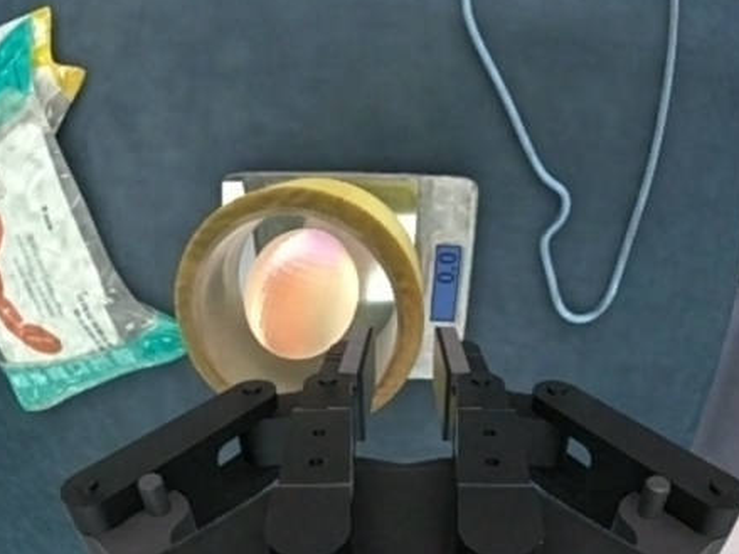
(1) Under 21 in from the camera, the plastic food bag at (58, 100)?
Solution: yes
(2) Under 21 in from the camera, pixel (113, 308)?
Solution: yes
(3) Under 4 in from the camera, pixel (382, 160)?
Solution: no
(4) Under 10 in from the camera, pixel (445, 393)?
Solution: yes
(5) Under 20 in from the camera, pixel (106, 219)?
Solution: yes
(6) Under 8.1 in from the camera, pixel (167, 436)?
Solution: yes
